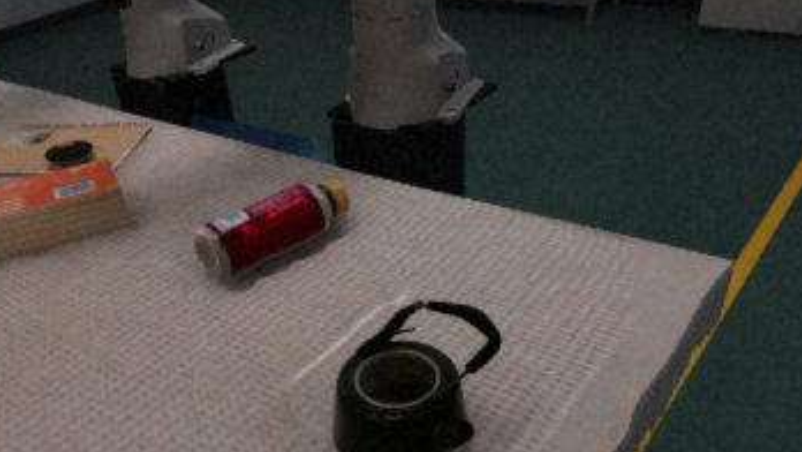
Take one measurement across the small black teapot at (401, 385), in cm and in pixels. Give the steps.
True size ~ 9.0 cm
Edges: (341, 367), (465, 404)
Size in pixels = sqrt((465 - 341)**2 + (404 - 367)**2) = 129 px
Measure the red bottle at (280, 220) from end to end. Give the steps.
True size ~ 15.0 cm
Edges: (200, 259), (331, 196)
Size in pixels = sqrt((331 - 200)**2 + (259 - 196)**2) = 145 px
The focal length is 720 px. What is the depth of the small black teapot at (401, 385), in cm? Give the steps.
Distance = focal length * true size / size in pixels = 720 * 9.0 / 129 = 50.2 cm
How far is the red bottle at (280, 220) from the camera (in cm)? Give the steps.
Distance = focal length * true size / size in pixels = 720 * 15.0 / 145 = 74.5 cm
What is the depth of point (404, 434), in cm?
46.2
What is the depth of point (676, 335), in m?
0.593
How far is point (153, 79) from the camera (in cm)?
123.3
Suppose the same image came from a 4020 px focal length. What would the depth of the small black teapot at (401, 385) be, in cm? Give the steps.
Distance = focal length * true size / size in pixels = 4020 * 9.0 / 129 = 280.5 cm
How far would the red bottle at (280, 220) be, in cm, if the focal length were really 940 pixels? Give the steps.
Distance = focal length * true size / size in pixels = 940 * 15.0 / 145 = 97.2 cm
